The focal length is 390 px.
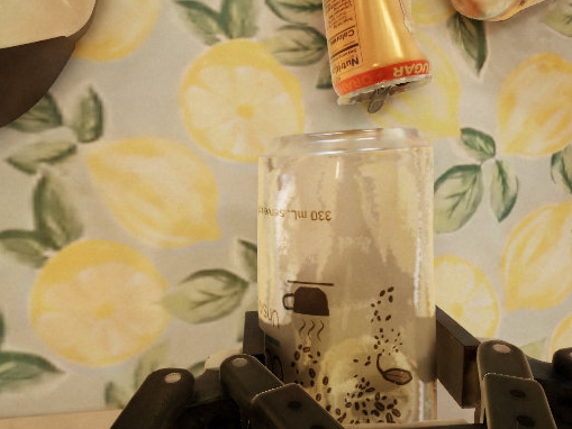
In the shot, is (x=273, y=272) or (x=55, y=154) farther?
(x=55, y=154)

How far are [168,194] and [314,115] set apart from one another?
0.341ft

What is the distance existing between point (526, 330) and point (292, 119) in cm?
22.8

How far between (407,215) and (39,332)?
21.7 cm

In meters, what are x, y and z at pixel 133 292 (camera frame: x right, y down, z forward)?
(-0.092, 0.047, 0.231)

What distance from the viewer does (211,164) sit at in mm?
238

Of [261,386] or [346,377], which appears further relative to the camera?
[346,377]

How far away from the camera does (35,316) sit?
220 millimetres

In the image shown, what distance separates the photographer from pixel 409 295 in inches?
4.79

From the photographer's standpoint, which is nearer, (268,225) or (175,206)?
(268,225)

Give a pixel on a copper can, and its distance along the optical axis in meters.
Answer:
[375,15], 0.200 meters

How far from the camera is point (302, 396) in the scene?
0.293 feet

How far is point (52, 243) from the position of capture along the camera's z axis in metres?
0.220

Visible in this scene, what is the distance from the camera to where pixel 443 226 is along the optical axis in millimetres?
276

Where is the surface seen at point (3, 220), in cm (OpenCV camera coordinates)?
(-15.9, 0.3, 21.4)

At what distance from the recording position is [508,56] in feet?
0.922

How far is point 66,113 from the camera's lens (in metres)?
0.219
